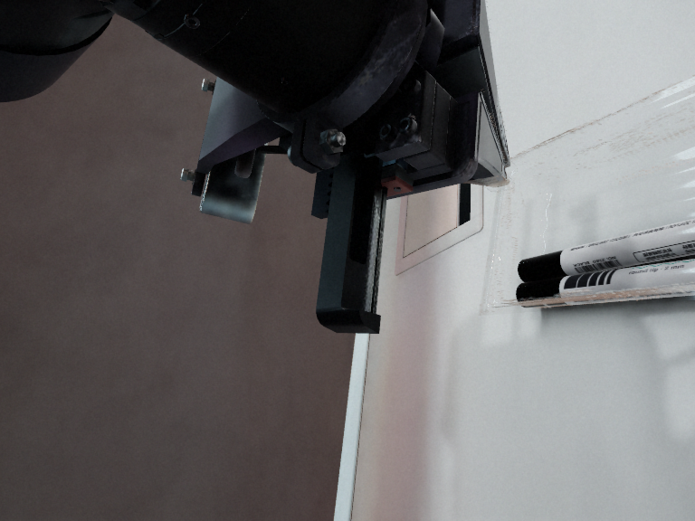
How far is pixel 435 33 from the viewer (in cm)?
13.9

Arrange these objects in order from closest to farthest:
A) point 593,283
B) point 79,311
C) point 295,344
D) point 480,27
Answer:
point 480,27 → point 593,283 → point 79,311 → point 295,344

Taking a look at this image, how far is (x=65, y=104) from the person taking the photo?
38.2cm

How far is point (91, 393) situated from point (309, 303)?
179 mm

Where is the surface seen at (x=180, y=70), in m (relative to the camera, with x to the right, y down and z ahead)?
(-0.151, -0.173, 0.443)

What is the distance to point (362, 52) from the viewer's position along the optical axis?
0.13 meters

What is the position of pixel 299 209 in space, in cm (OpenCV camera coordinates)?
(-4.5, -4.8, 45.6)

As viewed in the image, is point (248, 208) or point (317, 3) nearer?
point (317, 3)

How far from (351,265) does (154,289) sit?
0.27 meters

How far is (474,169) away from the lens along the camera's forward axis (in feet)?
0.48

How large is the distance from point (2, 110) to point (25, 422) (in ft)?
0.73

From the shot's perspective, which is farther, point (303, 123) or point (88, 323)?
point (88, 323)

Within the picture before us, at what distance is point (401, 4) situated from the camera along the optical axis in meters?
0.12

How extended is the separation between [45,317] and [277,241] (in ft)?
0.60

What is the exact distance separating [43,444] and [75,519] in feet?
0.17

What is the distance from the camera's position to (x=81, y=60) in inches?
15.77

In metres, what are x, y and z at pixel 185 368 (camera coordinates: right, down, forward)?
(-0.120, 0.080, 0.362)

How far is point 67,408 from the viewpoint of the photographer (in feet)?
1.05

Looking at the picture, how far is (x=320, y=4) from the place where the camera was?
11.4cm

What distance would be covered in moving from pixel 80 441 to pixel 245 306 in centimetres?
14.6

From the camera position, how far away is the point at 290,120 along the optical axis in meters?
0.14

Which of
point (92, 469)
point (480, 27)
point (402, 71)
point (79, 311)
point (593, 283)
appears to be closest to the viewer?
point (402, 71)

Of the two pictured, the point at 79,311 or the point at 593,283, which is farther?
the point at 79,311
